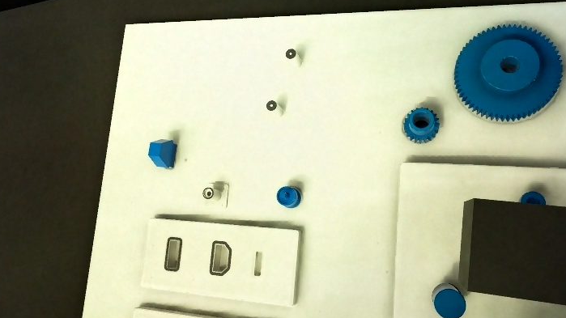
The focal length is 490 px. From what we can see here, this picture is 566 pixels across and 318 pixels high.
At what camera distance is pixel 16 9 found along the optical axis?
0.456 metres

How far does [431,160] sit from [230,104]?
0.152 m

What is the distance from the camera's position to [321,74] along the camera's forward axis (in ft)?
1.162

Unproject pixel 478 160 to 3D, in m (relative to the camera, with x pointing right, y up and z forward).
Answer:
(0.126, -0.001, 0.314)

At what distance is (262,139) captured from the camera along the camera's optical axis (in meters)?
0.357

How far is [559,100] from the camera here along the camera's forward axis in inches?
12.13

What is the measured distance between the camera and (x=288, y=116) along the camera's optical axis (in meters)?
0.355

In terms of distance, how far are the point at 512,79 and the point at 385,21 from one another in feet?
0.319

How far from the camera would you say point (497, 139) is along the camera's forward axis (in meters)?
0.314

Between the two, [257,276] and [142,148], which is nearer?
[257,276]

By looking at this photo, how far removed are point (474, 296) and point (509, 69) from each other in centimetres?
14.7

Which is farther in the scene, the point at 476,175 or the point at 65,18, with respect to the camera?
the point at 65,18

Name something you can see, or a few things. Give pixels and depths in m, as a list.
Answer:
- small blue stepped cylinder (291,196): 0.329 m

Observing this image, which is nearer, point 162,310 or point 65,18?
point 162,310

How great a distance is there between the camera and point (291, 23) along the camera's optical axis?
0.368 meters

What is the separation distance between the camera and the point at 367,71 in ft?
1.133

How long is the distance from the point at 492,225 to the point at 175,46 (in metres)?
0.318

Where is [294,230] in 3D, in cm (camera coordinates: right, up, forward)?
(0.8, -4.8, 33.0)
